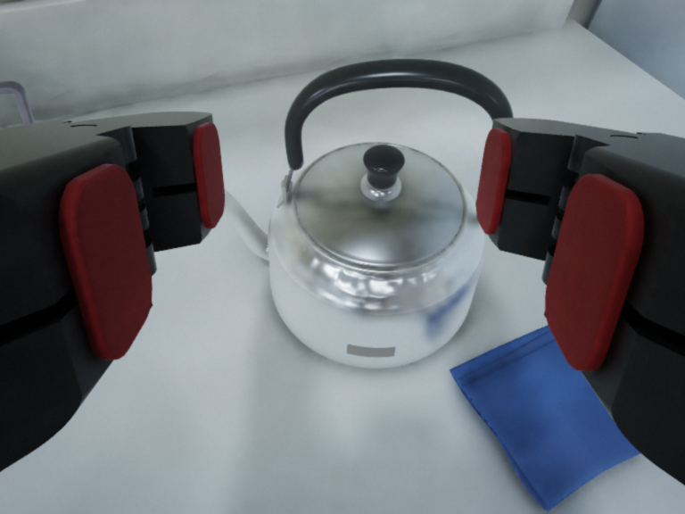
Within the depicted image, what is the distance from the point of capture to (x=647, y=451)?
0.210ft

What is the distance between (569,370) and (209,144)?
281mm

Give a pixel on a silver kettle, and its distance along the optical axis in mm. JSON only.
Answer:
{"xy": [392, 299], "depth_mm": 242}

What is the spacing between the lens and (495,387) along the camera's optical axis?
28.1 cm

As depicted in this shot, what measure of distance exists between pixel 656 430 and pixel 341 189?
0.216 m

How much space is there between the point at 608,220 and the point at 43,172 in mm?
89

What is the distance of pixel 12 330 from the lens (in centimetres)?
6.0

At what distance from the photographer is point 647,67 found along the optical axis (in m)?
0.560

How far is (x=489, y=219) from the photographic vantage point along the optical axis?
0.139 m

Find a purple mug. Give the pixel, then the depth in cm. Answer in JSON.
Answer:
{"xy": [22, 104], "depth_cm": 36.6}

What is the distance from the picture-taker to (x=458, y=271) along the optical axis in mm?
253

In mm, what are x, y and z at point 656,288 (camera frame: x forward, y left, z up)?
(59, -45, -4)

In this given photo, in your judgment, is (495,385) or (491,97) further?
(495,385)

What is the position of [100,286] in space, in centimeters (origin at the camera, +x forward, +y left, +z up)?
(7.0, 4.1, -0.5)

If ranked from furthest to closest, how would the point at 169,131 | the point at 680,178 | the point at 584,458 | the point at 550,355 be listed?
1. the point at 550,355
2. the point at 584,458
3. the point at 169,131
4. the point at 680,178

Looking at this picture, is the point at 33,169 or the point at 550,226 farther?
the point at 550,226

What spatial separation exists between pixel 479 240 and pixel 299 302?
124 mm

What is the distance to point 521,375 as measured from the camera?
287mm

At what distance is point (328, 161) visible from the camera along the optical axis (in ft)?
0.936
